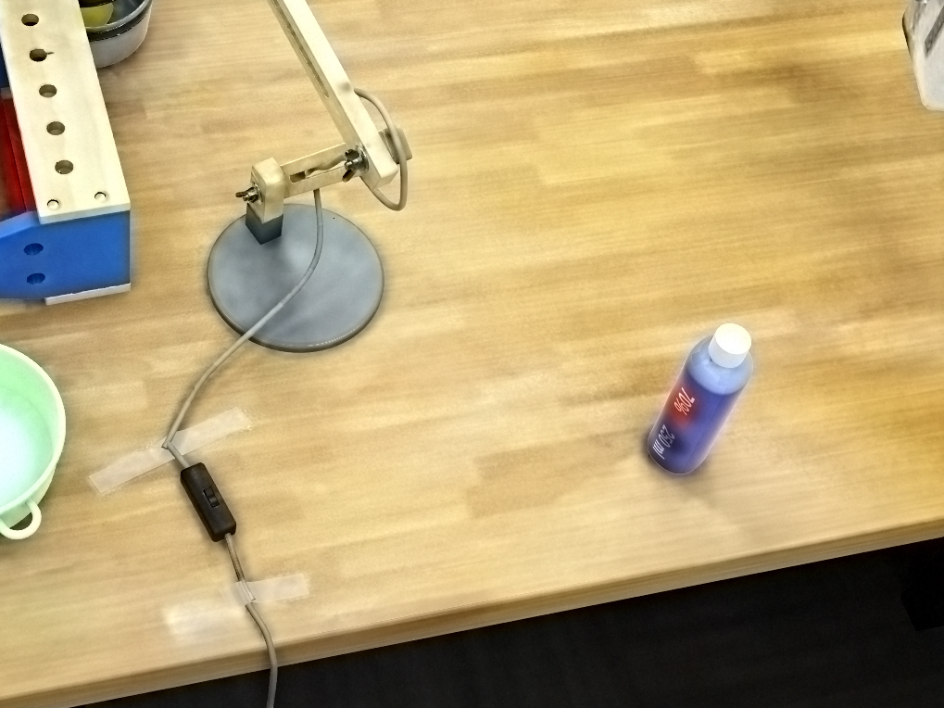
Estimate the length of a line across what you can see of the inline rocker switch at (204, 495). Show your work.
Physical size ≈ 6.0 cm
Endpoints: (189, 467), (225, 534)
Size in the image = √((225 - 189)² + (534 - 467)²) = 76 px
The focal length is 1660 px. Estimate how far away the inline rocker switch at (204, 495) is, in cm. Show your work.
Depth = focal length × physical size / size in the image = 1660 × 6.0 / 76 = 131.1 cm
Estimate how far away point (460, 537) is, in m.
1.269
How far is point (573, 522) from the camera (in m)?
1.287
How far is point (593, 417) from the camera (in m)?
1.347
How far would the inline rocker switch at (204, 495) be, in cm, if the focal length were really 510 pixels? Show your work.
Depth = focal length × physical size / size in the image = 510 × 6.0 / 76 = 40.3 cm
